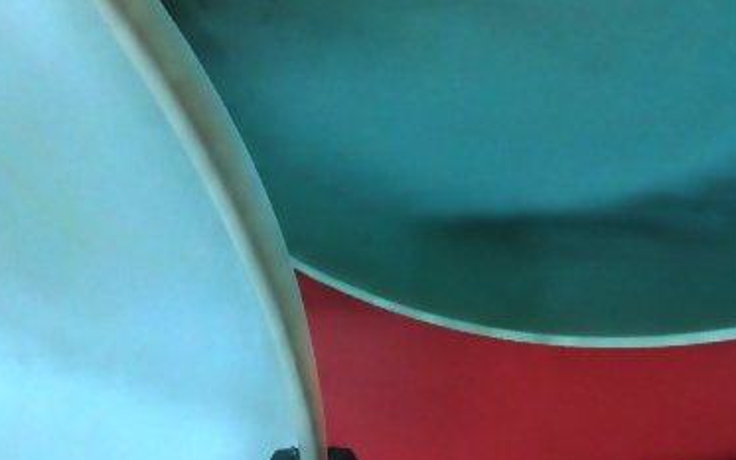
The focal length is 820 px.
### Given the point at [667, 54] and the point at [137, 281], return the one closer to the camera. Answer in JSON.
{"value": "point at [137, 281]"}

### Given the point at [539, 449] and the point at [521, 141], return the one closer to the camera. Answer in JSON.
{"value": "point at [521, 141]"}

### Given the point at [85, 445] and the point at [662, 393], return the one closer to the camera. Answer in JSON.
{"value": "point at [85, 445]"}

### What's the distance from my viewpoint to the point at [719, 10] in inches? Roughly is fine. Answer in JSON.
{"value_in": 5}

